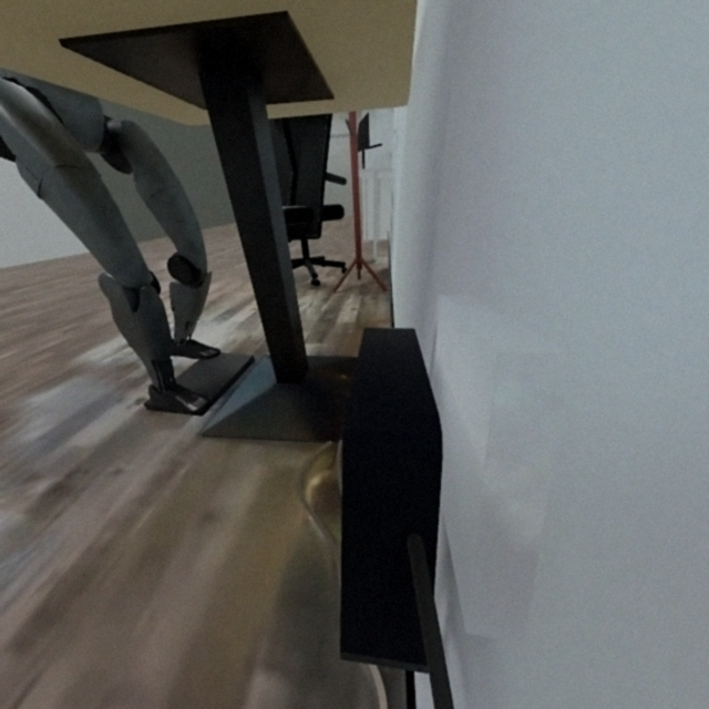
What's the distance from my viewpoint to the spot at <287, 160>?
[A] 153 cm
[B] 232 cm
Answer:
[A] 153 cm
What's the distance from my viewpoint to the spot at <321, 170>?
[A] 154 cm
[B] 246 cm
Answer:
[A] 154 cm
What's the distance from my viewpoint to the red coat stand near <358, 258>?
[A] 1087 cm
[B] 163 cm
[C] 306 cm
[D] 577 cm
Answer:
[B] 163 cm
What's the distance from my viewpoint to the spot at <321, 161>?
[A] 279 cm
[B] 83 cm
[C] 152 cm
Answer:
[C] 152 cm
